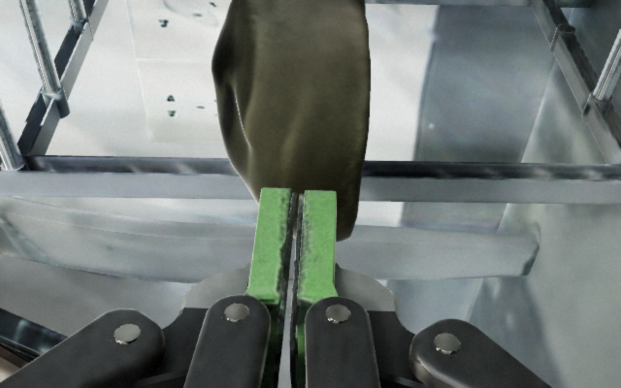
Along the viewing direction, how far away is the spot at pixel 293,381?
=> Around 0.12 m.
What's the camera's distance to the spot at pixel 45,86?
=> Around 0.36 m.
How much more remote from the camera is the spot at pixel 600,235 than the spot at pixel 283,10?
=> Around 0.28 m.
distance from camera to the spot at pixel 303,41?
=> Around 0.18 m.
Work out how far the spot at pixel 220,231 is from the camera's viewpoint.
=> Around 0.53 m.
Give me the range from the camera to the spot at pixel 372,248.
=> Around 0.55 m.
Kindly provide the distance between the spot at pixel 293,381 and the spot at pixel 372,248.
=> Around 0.43 m.
